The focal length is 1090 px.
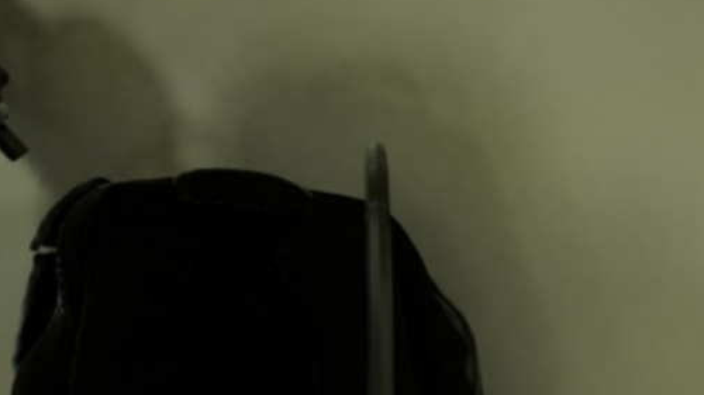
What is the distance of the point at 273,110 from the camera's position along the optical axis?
2.881 feet

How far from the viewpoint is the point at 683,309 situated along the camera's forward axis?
0.76m

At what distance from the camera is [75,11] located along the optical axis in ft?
3.11

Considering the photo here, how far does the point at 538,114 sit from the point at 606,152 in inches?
2.20

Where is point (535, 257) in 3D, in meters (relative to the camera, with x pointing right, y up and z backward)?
(0.136, -0.045, -0.801)

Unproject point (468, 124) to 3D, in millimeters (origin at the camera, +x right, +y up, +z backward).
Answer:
(85, 54, -799)

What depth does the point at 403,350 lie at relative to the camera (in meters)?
0.71

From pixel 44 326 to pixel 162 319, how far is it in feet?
0.71

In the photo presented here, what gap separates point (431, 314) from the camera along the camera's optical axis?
74.8cm

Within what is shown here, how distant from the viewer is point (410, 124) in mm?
822

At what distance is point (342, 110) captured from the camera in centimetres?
84.8

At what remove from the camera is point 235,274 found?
74.7 cm

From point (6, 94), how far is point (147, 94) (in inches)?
6.04

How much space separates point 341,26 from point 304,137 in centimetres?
9.6

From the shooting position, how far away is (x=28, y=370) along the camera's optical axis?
81.2 cm

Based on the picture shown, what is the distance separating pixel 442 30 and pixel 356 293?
208 millimetres

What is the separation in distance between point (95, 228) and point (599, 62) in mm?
351

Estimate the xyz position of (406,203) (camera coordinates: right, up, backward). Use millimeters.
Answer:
(42, -4, -842)
